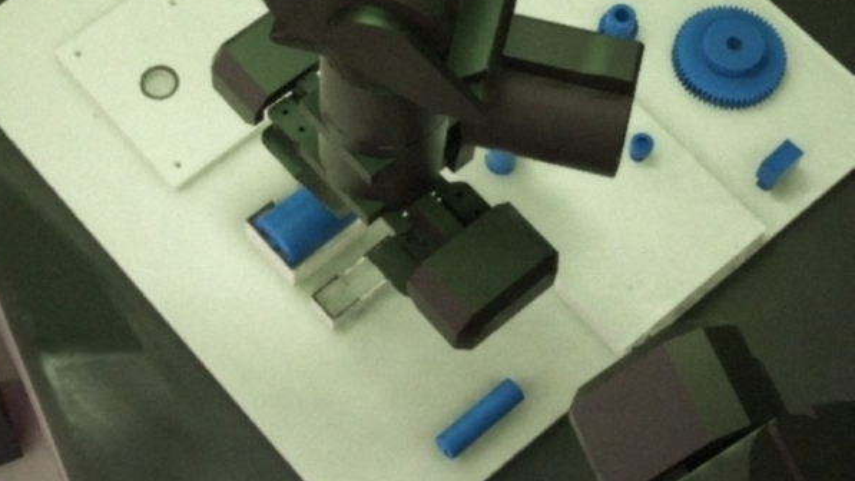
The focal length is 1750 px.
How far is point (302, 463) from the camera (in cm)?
88.2
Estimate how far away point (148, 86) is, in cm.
97.6
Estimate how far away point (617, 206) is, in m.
0.928
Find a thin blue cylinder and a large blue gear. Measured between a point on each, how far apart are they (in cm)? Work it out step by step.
Thin blue cylinder: pixel (500, 401), depth: about 88.1 cm
Large blue gear: pixel (725, 45), depth: about 96.3 cm
Gap in the image plane: about 22.9 cm
Depth gap = 96.3 - 88.1 = 8.2 cm
Distance = sqrt(gap in the image plane^2 + depth gap^2) = sqrt(22.9^2 + 8.2^2) = 24.3 cm
